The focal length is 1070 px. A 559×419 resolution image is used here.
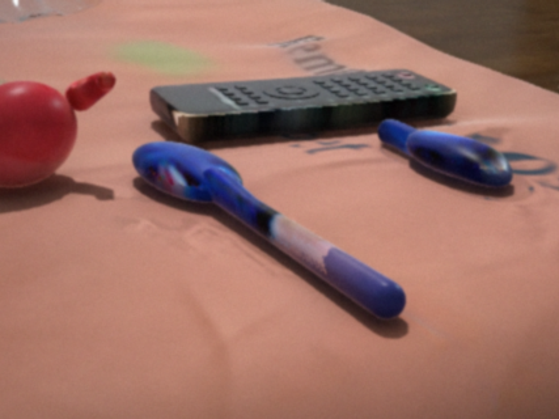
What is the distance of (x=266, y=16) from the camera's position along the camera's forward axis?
876 mm

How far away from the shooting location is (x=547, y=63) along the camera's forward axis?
258.1cm

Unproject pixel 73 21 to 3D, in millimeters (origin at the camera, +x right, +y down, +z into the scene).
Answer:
(-154, -141, 800)

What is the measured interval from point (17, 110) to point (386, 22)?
256.9 centimetres

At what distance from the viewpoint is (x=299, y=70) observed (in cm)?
72.8

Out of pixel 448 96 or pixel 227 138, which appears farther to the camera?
pixel 448 96

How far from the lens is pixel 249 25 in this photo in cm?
85.2

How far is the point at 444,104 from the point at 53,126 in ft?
0.78

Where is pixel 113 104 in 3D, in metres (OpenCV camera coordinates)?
(-0.096, -0.061, 0.613)

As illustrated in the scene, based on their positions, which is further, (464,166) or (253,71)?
(253,71)

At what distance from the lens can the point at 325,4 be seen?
3.066ft

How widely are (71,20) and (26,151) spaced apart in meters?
0.37

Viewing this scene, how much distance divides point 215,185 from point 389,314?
0.388 feet

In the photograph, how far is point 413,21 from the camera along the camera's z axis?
9.745ft

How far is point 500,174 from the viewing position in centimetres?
45.9

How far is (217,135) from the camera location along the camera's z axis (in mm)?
550

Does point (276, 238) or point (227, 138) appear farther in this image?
point (227, 138)

